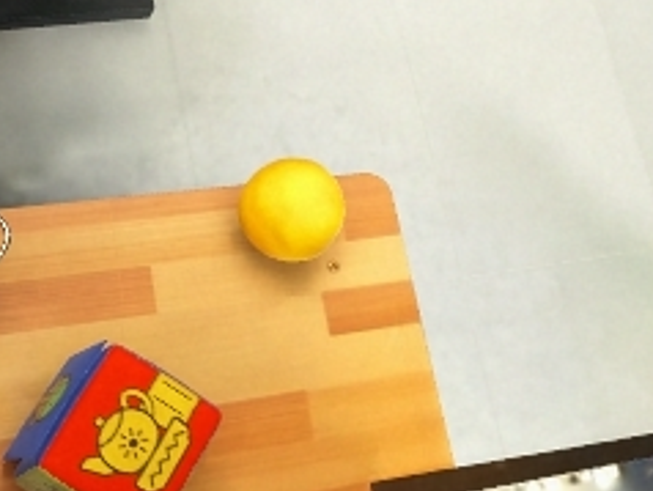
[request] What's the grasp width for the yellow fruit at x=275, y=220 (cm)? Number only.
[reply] 6.5
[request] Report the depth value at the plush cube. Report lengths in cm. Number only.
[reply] 67.4
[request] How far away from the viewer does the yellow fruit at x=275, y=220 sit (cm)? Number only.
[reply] 78.3
